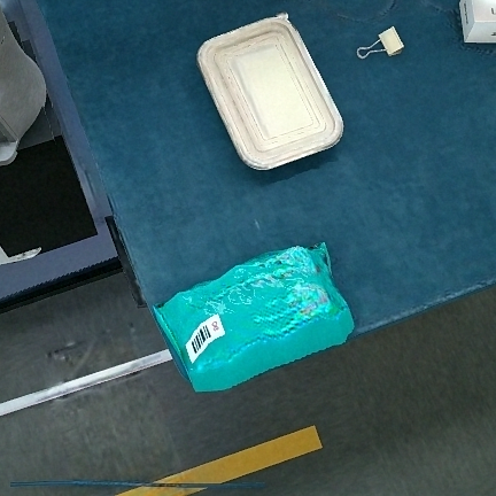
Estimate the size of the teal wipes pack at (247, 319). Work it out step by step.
Physical span ~ 18.9 cm
Edges: (175, 348), (336, 285)
Span in the image = sqrt((336 - 175)**2 + (348 - 285)**2) = 173 px
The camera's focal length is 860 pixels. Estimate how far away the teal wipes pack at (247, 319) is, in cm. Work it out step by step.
Distance = focal length * physical span / span in the image = 860 * 18.9 / 173 = 94.0 cm
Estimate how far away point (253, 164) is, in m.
0.98
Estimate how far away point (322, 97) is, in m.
1.01
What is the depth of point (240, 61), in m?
1.02
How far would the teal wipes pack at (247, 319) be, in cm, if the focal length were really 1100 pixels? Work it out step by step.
Distance = focal length * physical span / span in the image = 1100 * 18.9 / 173 = 120.2 cm
